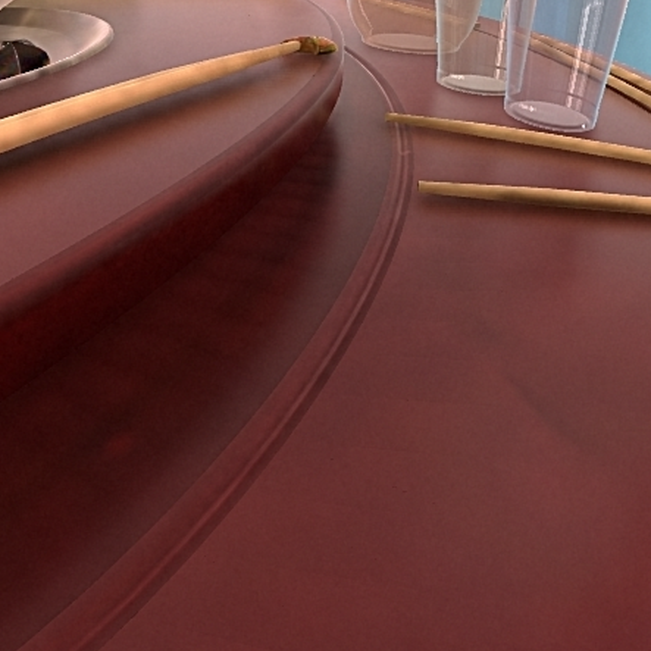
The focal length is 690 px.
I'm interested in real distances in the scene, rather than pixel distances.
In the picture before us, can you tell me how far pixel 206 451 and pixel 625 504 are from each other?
77 millimetres

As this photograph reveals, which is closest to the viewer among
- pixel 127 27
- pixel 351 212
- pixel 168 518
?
pixel 168 518

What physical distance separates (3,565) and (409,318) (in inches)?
4.15

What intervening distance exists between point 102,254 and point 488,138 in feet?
0.709

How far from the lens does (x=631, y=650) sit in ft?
0.298

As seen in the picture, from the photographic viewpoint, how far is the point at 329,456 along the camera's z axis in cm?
12.5

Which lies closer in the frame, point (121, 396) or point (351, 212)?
point (121, 396)

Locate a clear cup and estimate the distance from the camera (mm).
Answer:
[582, 15], 265 mm

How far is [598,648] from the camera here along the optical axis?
92 mm

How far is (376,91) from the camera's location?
0.342m

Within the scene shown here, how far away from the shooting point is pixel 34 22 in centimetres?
33.3

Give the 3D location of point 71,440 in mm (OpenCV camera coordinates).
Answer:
(-46, 22, 121)

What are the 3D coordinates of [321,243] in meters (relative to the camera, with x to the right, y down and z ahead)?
(-0.001, -0.023, 0.195)

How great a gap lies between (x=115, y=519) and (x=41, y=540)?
0.013 metres

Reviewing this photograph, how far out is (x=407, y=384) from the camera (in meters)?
0.144

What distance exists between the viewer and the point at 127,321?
6.12 inches

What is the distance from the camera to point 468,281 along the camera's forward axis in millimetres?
181

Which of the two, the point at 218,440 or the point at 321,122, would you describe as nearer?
the point at 218,440
